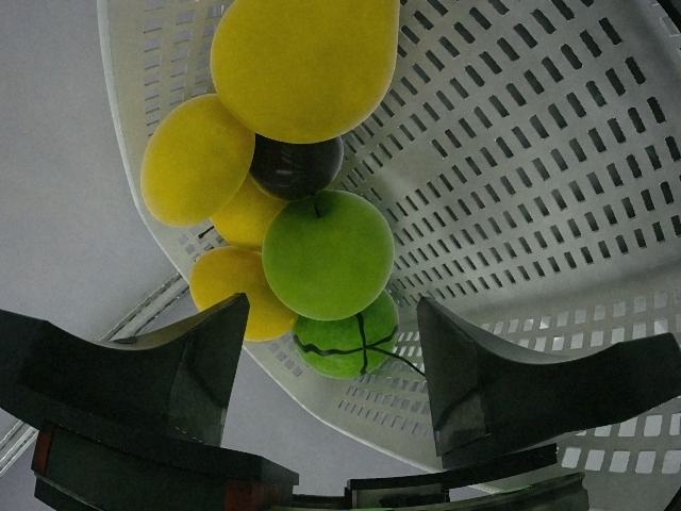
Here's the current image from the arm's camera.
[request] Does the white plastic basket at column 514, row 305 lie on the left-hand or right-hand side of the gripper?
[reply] right
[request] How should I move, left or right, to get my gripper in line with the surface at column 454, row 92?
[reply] right
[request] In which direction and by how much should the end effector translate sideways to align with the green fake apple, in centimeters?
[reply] 0.8 centimeters left
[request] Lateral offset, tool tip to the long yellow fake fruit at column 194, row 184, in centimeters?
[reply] 5.1 centimeters left
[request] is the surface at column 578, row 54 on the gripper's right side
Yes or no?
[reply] yes
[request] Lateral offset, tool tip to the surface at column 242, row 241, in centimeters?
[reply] 6.2 centimeters left
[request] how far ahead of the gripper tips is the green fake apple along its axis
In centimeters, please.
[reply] 1.2 centimeters
